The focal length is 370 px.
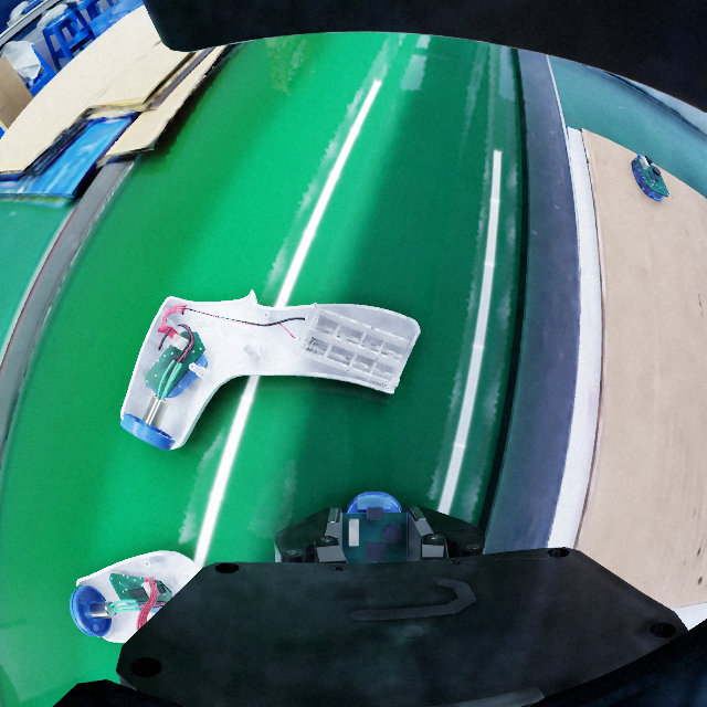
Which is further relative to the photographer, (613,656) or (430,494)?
(430,494)

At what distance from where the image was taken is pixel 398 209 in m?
0.225

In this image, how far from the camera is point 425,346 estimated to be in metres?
0.197

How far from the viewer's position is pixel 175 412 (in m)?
0.183

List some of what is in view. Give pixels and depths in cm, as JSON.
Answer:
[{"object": "flat carton", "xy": [150, 136], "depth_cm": 23.5}]

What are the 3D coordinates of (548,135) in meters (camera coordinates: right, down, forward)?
(0.163, -0.182, 0.238)

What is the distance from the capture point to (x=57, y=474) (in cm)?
17.2

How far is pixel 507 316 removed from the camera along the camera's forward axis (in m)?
0.202

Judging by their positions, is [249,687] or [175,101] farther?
[175,101]

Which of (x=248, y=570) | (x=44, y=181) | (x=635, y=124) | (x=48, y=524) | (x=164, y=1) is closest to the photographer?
(x=164, y=1)

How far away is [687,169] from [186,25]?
1.554 ft

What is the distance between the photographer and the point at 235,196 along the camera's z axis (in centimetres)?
23.0

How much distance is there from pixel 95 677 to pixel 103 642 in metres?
0.038

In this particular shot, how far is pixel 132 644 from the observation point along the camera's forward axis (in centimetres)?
3.2

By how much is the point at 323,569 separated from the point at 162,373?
15.2cm

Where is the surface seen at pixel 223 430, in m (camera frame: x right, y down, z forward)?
(-0.069, 0.041, 0.183)

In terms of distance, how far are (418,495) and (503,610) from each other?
0.132m

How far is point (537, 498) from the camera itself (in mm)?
159
